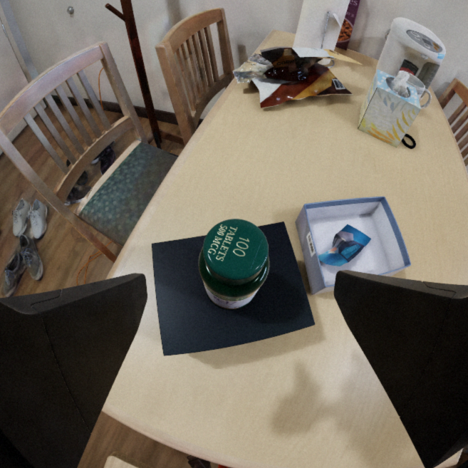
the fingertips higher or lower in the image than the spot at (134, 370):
higher
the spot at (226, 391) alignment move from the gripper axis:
0.2 centimetres to the left, 23.1 centimetres down
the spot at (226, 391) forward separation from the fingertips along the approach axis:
16.0 centimetres
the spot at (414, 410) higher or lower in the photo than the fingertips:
lower
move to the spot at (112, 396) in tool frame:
16.2 centimetres to the left, 25.2 centimetres down, 14.4 centimetres forward
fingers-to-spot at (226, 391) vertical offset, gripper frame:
23.1 centimetres down
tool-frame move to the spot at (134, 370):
12.9 centimetres to the left, 21.5 centimetres down, 17.2 centimetres forward
